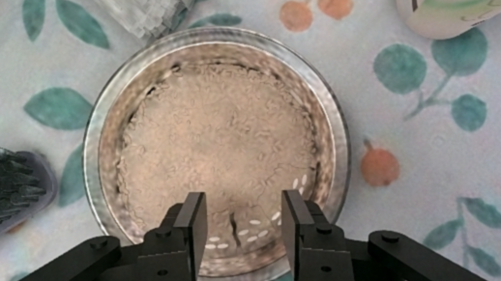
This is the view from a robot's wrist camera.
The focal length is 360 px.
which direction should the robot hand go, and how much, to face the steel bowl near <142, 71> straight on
52 mm to the left, then 58 mm up

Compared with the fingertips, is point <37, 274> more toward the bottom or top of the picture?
Bottom

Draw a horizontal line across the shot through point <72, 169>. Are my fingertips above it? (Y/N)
N

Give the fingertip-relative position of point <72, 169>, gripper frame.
103 mm to the left, then 1 mm up, then 68 mm forward

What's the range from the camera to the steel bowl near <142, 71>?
About 185 mm

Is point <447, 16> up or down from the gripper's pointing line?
Up

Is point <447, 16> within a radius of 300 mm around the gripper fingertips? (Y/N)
Y

